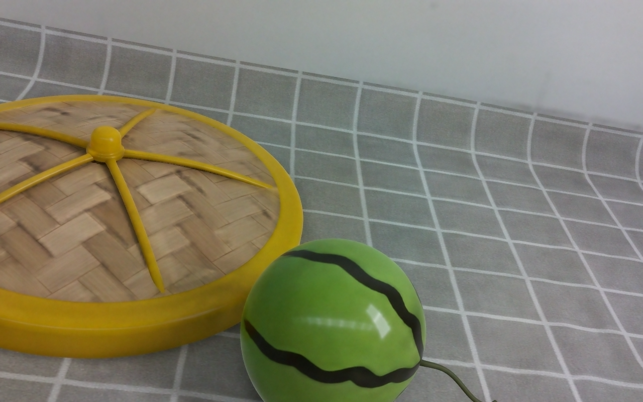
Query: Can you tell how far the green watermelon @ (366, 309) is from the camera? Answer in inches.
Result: around 9.9 inches
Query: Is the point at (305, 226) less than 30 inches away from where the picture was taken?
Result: yes
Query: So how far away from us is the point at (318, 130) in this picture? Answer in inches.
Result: around 20.3 inches
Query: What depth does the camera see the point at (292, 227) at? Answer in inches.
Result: around 14.7 inches
